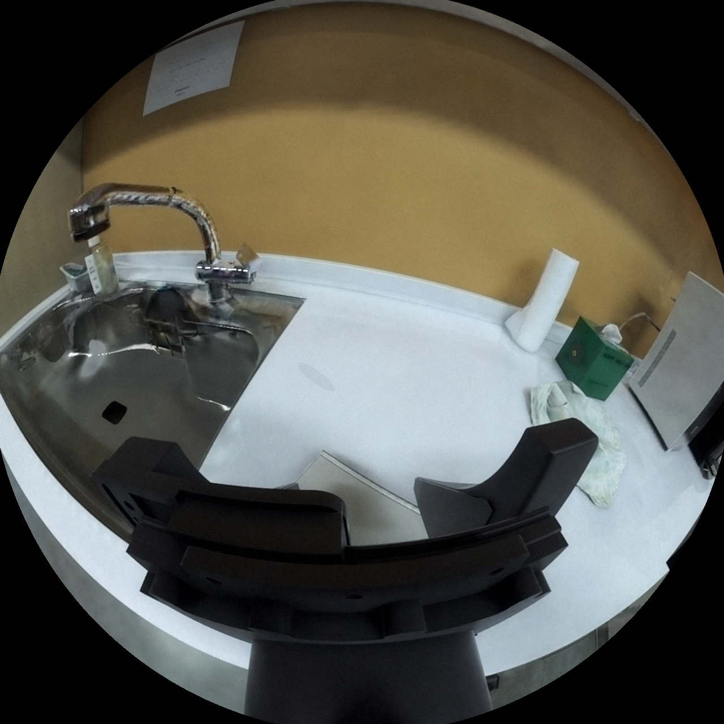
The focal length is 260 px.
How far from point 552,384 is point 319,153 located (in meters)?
0.588

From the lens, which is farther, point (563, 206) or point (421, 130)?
point (563, 206)

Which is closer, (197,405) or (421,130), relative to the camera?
(421,130)

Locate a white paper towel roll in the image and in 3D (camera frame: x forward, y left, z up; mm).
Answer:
[520,324], at (459, -329, 77)

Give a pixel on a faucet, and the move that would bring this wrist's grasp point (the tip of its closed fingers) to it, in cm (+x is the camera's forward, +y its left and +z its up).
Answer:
(125, 192), offset (2.9, 30.1, 29.6)

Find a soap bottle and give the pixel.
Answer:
(100, 276)

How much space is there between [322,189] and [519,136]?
0.422 metres

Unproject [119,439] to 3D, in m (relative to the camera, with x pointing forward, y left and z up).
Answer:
(0.360, 0.524, -0.167)

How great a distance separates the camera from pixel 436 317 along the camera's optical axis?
0.498 m

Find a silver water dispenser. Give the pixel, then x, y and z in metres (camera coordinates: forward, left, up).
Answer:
(650, 375), at (0.355, -0.742, -0.034)

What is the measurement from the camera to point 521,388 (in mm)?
360

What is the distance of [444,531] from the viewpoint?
0.093 m

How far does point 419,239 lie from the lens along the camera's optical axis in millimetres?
473

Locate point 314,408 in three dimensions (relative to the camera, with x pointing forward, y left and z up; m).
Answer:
(0.275, 0.052, -0.051)

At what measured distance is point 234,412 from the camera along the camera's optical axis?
25.0cm

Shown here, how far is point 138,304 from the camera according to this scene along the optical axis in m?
0.494

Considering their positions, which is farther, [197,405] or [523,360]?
[197,405]

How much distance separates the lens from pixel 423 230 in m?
0.460

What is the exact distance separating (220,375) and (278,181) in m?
0.415

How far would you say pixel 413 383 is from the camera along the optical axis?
33.2 cm

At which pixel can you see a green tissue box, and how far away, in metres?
(576,359), 0.388 metres

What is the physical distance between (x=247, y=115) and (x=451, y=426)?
0.684 m
